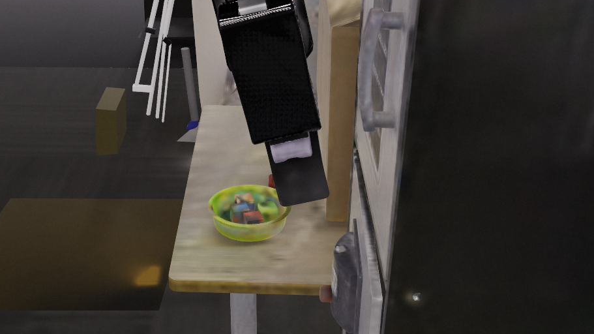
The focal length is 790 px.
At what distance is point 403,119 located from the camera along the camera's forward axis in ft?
1.93

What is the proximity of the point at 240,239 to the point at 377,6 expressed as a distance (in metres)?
0.52

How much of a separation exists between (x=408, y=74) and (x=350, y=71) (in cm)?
53.3

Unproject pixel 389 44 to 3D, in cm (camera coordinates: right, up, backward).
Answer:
(7.6, 10.0, -64.4)

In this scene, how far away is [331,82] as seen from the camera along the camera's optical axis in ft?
3.64

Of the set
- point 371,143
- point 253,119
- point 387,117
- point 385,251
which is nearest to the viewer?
point 253,119

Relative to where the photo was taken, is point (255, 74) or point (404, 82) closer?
point (255, 74)

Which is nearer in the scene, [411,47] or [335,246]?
[411,47]

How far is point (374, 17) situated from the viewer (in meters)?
0.57

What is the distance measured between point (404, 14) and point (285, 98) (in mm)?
314

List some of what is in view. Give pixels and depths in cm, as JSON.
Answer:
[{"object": "fridge door", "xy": [358, 276], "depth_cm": 75.5}]

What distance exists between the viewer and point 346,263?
31.01 inches

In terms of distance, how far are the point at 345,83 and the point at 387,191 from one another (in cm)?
48.3

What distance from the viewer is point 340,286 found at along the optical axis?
79.3cm

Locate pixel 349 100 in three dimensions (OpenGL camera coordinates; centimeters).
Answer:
(7.5, 9.4, -112.3)

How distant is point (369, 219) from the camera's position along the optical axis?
0.78 m

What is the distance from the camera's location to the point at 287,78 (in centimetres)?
27.6

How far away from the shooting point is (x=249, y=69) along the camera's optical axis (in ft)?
0.89
